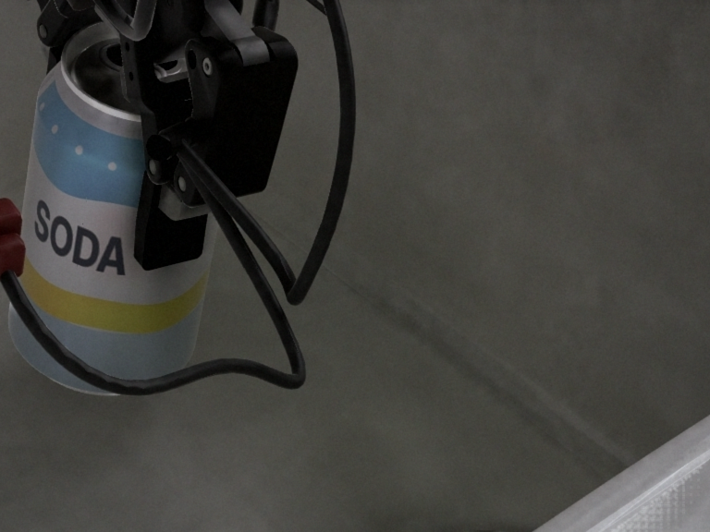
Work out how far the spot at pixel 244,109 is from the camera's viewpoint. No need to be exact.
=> 86 cm
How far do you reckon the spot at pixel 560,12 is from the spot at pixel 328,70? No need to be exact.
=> 13 cm
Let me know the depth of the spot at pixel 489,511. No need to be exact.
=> 100 cm
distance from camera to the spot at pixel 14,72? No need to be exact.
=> 106 cm
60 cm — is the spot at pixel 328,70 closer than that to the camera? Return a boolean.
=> False
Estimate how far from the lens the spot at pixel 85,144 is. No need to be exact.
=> 91 cm
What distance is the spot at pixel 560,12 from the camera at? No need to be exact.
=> 96 cm
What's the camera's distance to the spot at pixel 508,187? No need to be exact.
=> 101 cm
